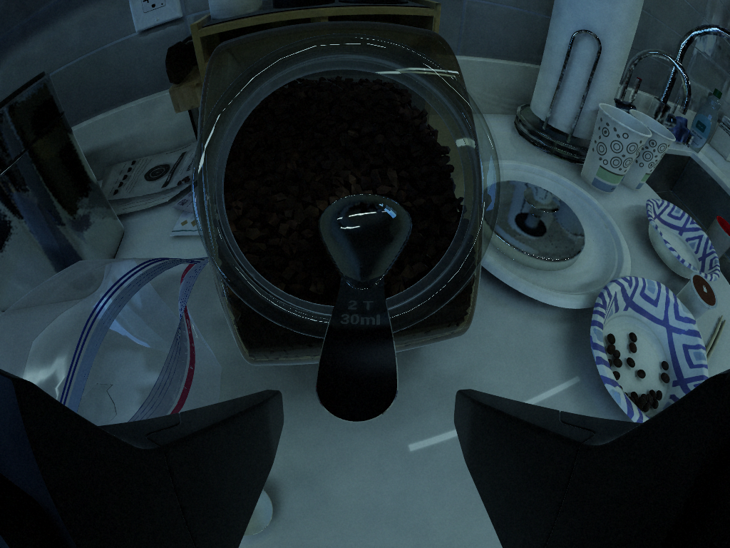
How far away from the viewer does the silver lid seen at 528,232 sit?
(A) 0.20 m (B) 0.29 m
(B)

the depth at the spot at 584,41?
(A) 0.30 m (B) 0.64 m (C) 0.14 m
(A)

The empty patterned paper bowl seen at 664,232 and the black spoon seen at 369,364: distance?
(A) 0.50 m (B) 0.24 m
(A)

